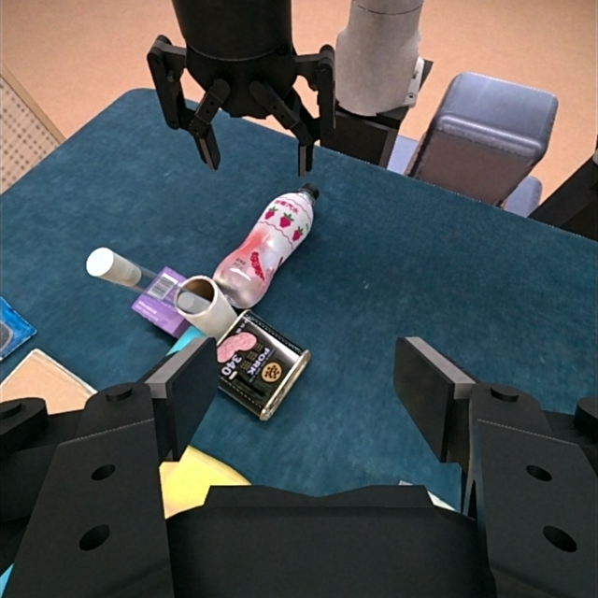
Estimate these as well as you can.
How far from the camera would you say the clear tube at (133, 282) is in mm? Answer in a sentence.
The camera is 216 mm from the clear tube at (133, 282).

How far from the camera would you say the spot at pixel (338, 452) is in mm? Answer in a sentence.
The camera is 330 mm from the spot at pixel (338, 452).

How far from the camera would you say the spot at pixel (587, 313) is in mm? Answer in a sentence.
The camera is 392 mm from the spot at pixel (587, 313).

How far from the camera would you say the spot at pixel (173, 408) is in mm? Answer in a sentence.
The camera is 71 mm from the spot at pixel (173, 408).

